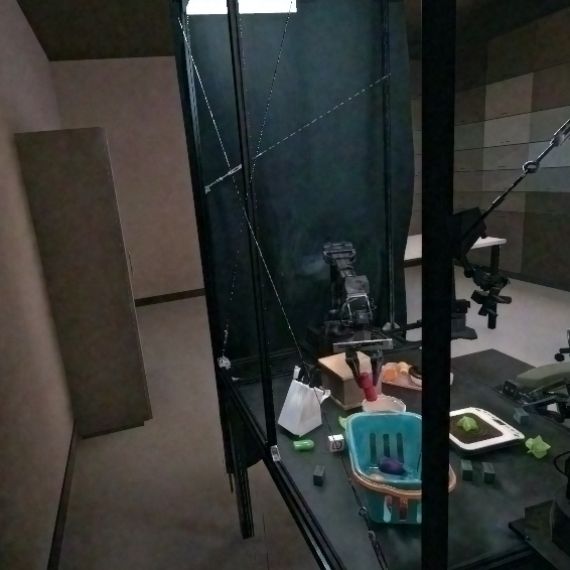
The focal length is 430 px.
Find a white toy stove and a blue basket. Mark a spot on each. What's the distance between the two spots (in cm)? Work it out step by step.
White toy stove: pixel (476, 441), depth ≈ 104.2 cm
Blue basket: pixel (360, 447), depth ≈ 103.2 cm
Gap across the image ≈ 28.7 cm
Depth gap = 104.2 - 103.2 = 1.0 cm
Total distance = sqrt(gap across the image^2 + depth gap^2) = sqrt(28.7^2 + 1.0^2) = 28.7 cm
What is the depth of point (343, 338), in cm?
156.9
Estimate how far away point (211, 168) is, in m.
1.515
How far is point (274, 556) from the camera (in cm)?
170.7
